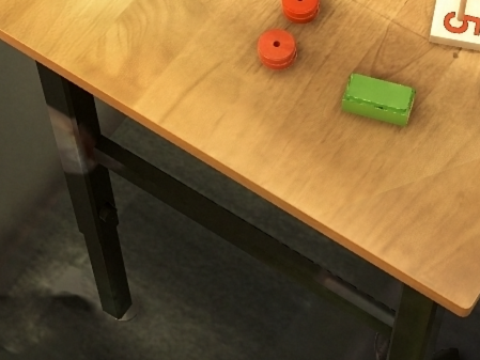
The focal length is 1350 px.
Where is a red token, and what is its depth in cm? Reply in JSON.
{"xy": [295, 0], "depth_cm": 133.9}
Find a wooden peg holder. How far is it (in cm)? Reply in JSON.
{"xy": [458, 26], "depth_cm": 133.9}
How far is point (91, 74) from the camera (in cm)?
130.4
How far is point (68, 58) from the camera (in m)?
1.314
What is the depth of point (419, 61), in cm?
132.8
